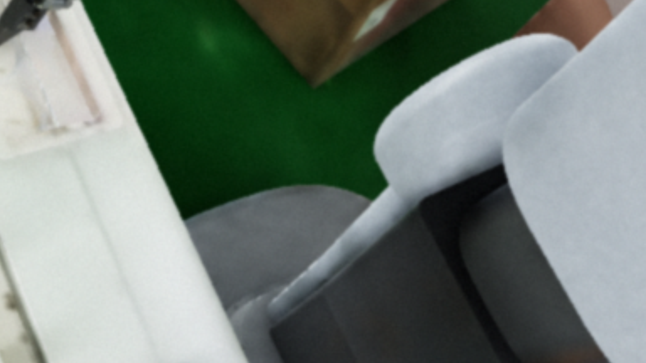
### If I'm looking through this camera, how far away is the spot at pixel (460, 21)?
About 1.776m.

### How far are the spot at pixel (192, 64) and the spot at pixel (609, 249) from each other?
About 1.205m.

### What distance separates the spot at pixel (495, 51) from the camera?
About 0.456m.

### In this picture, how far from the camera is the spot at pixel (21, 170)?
About 0.479m.

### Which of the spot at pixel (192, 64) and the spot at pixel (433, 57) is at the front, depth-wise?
The spot at pixel (192, 64).

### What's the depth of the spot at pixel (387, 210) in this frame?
About 0.549m.

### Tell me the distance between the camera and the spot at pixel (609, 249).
About 0.334m.

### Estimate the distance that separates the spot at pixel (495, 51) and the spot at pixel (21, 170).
About 0.307m.

